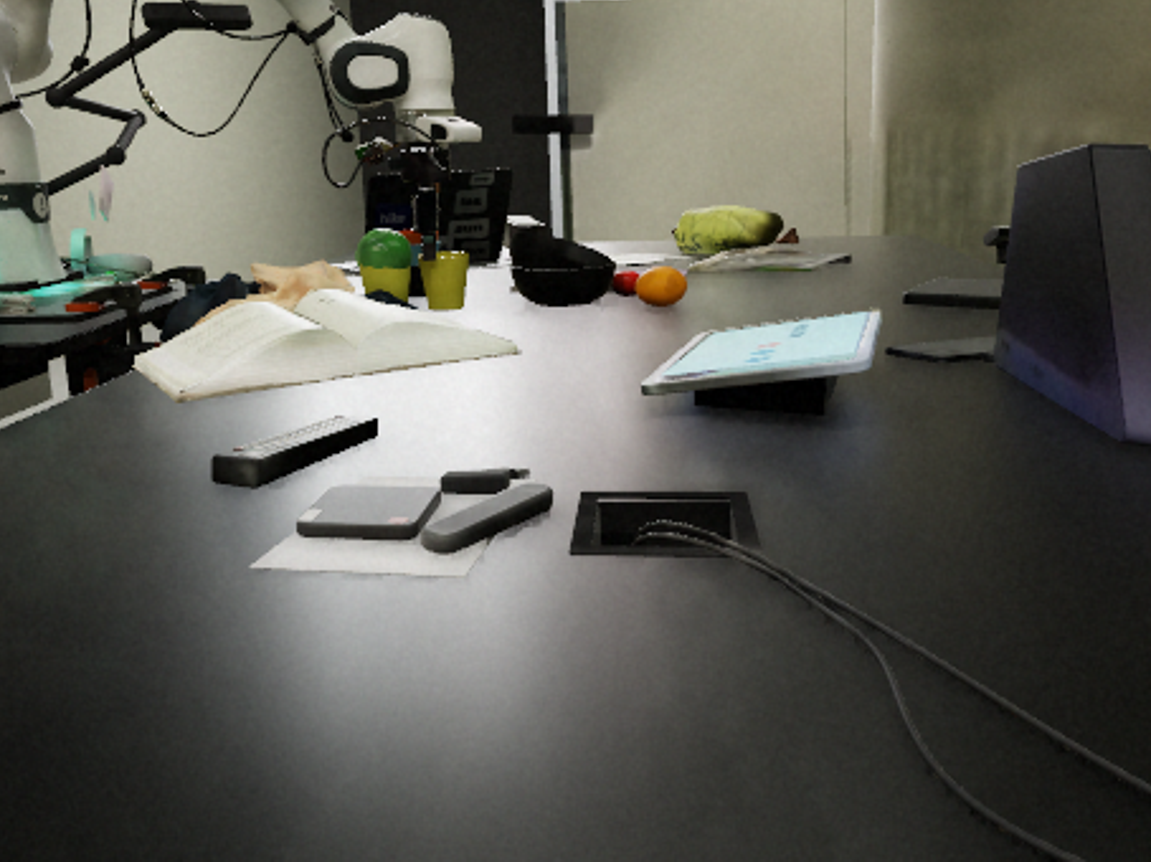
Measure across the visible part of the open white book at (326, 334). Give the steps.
Real size ≈ 37.3 cm
Edge pixels: (134, 362), (450, 317)
Apparent size = √((450 − 134)² + (362 − 317)²) = 319 px
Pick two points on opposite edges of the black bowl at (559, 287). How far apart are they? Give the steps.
Real size ≈ 14.9 cm
Edge pixels: (514, 285), (613, 283)
Apparent size = √((613 − 514)² + (285 − 283)²) = 99 px
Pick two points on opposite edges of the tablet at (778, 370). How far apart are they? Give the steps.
Real size ≈ 20.5 cm
Edge pixels: (641, 390), (871, 358)
Apparent size = √((871 − 641)² + (390 − 358)²) = 232 px
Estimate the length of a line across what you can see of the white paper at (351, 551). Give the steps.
Real size ≈ 13.3 cm
Edge pixels: (274, 549), (478, 556)
Apparent size = √((478 − 274)² + (556 − 549)²) = 204 px
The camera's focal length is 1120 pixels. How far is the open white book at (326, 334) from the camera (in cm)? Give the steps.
Depth = focal length × real size ÷ apparent size = 1120 × 37.3 ÷ 319 = 131.0 cm
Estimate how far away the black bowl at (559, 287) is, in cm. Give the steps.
Depth = focal length × real size ÷ apparent size = 1120 × 14.9 ÷ 99 = 168.6 cm
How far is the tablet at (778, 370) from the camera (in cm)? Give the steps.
Depth = focal length × real size ÷ apparent size = 1120 × 20.5 ÷ 232 = 99.0 cm
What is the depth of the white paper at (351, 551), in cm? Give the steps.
Depth = focal length × real size ÷ apparent size = 1120 × 13.3 ÷ 204 = 73.0 cm
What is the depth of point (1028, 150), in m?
2.83
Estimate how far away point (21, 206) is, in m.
1.58
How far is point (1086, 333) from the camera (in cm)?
94.9
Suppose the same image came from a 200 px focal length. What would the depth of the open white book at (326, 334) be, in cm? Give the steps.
Depth = focal length × real size ÷ apparent size = 200 × 37.3 ÷ 319 = 23.4 cm
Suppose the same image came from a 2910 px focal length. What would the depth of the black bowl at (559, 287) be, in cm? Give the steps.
Depth = focal length × real size ÷ apparent size = 2910 × 14.9 ÷ 99 = 438.0 cm
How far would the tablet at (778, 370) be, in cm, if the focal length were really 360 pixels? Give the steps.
Depth = focal length × real size ÷ apparent size = 360 × 20.5 ÷ 232 = 31.8 cm
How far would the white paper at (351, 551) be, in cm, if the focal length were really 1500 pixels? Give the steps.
Depth = focal length × real size ÷ apparent size = 1500 × 13.3 ÷ 204 = 97.8 cm
